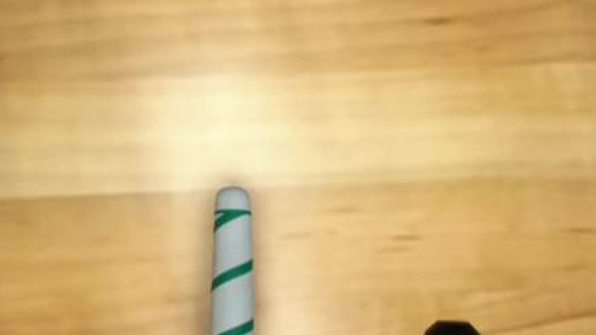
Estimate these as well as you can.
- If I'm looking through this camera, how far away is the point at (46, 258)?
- Looks like 0.25 m.
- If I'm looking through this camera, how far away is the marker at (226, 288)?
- Looks like 0.25 m.
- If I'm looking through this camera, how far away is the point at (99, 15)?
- Looks like 0.26 m.
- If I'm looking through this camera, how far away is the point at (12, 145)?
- Looks like 0.26 m.
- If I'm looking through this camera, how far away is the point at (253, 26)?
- Looks like 0.27 m.
